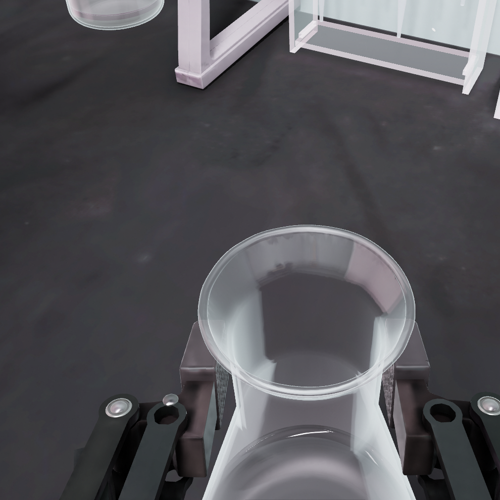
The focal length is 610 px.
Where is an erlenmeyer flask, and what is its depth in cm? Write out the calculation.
Position in the image: (297, 398)
Endpoints: (218, 362), (394, 362)
Size in the image = 394 − 218 = 176 px
Real size ≈ 3.4 cm
Distance from the camera = focal length × real size / size in the image = 610 × 3.4 / 176 = 11.8 cm
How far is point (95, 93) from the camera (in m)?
0.47
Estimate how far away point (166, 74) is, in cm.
49.6
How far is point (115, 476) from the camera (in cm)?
12.6
